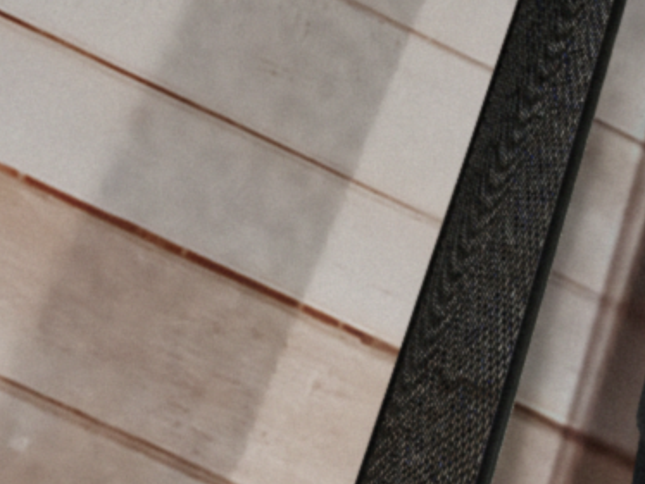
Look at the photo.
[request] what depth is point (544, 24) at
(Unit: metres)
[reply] 0.466 m
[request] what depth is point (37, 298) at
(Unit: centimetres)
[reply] 47.3 cm
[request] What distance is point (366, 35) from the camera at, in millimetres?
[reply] 551 mm
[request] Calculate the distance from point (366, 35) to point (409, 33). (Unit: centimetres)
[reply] 1.7 cm
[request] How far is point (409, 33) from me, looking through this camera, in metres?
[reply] 0.557 m
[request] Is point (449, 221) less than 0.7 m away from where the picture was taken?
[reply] yes
